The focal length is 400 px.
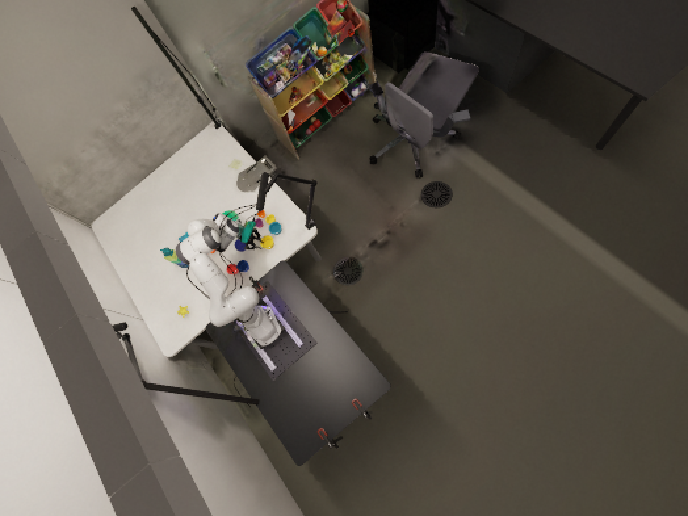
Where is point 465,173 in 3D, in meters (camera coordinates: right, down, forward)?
(0.861, -0.607, 3.085)

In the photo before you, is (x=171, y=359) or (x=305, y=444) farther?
(x=171, y=359)

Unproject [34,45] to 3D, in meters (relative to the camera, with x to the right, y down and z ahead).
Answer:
(-1.479, -1.019, 1.757)

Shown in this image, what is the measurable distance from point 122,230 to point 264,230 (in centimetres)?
106.2

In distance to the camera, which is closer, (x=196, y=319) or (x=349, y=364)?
(x=349, y=364)

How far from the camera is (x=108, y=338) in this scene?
504 mm

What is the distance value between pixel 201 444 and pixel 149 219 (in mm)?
1518

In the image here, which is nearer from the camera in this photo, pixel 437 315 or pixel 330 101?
pixel 437 315

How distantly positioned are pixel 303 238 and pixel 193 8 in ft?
4.935

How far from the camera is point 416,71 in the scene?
2.959 metres

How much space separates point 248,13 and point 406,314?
2.240 m

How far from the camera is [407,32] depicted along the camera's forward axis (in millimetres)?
3087

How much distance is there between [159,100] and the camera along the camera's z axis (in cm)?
241.9

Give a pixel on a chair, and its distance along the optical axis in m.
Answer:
(439, 93), 2.875 m

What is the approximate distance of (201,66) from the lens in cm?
258.7

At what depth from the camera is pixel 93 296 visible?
1.792 feet

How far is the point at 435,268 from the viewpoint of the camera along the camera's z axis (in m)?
2.895

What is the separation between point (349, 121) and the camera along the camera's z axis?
3.382 m
